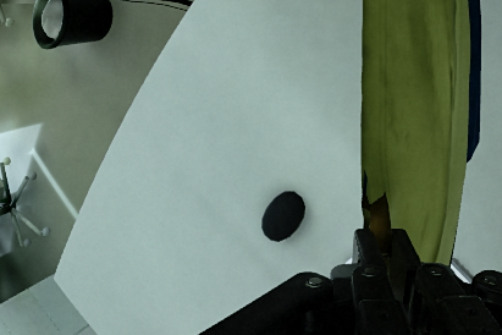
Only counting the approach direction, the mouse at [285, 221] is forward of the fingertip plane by 40 centimetres.
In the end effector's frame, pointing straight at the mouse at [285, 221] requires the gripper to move down.
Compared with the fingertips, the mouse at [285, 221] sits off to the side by 6 centimetres to the left.
